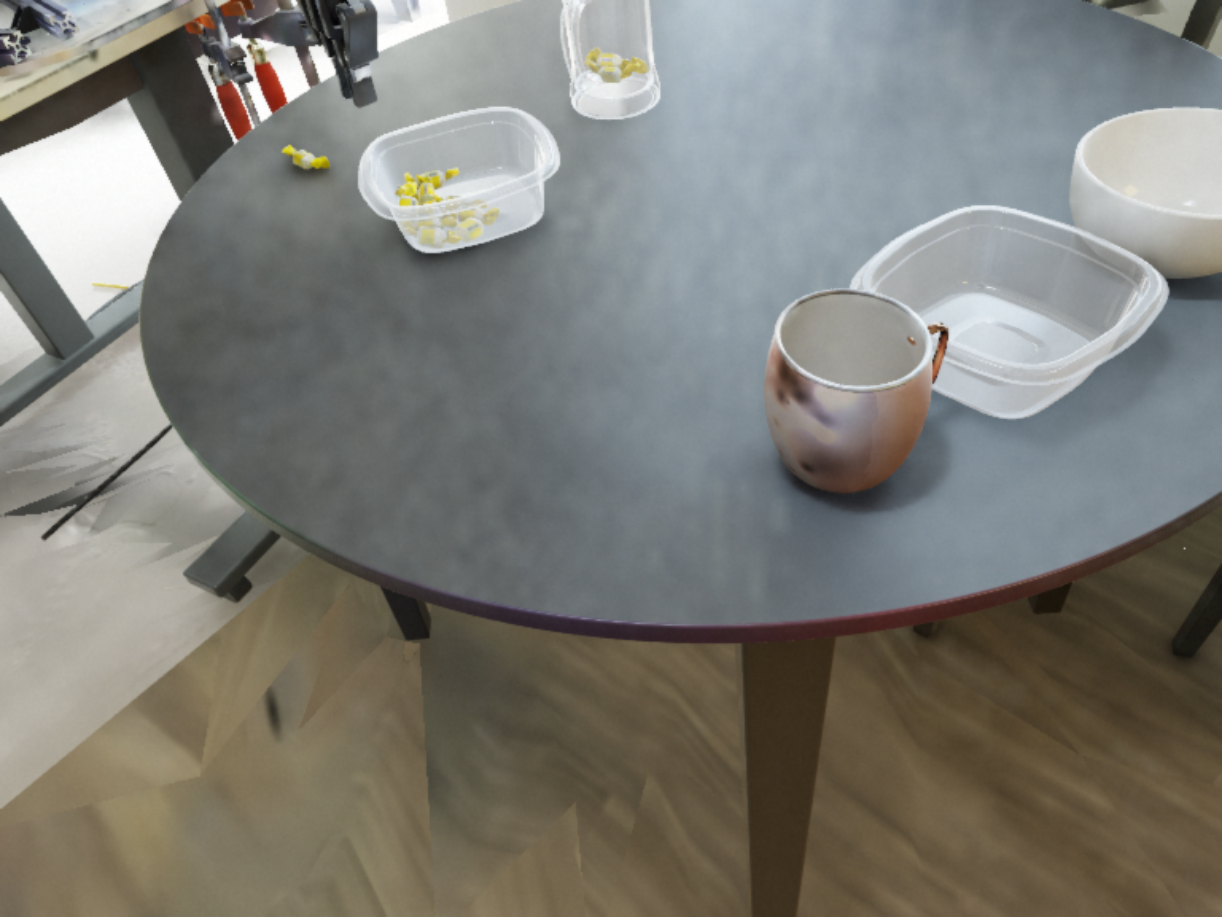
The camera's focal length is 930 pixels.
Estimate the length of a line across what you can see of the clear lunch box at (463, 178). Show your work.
True size ≈ 17.0 cm
Edge pixels: (369, 206), (558, 152)
Apparent size = √((558 − 369)² + (206 − 152)²) = 197 px
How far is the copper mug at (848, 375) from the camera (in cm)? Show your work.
True size ≈ 12.1 cm
Edge pixels: (816, 486), (873, 293)
Apparent size = √((873 − 816)² + (486 − 293)²) = 201 px
Depth = focal length × true size ÷ apparent size = 930 × 12.1 ÷ 201 = 56.0 cm
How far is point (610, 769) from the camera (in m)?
1.25
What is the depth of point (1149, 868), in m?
1.09
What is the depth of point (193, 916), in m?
1.18
